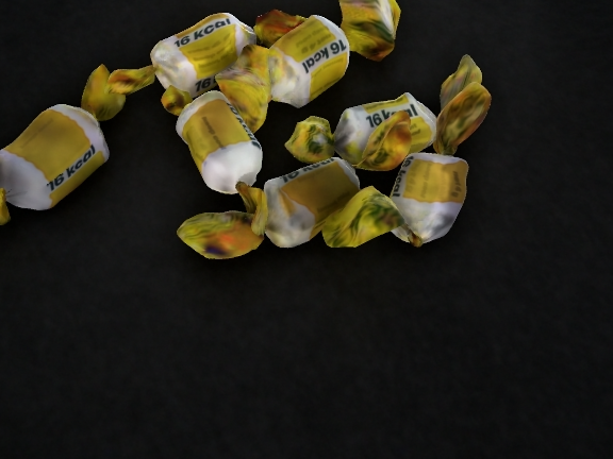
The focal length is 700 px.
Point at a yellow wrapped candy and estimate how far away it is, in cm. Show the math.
Position in the image: (318, 50)
Edges: (297, 26), (330, 86)
Span in pixels = sqrt((330 - 297)^2 + (86 - 26)^2) = 68 px
True span: about 1.7 cm
Depth = focal length * true span / span in pixels = 700 * 1.7 / 68 = 17.5 cm
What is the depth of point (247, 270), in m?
0.160
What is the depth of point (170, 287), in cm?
15.8
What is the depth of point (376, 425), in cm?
14.5
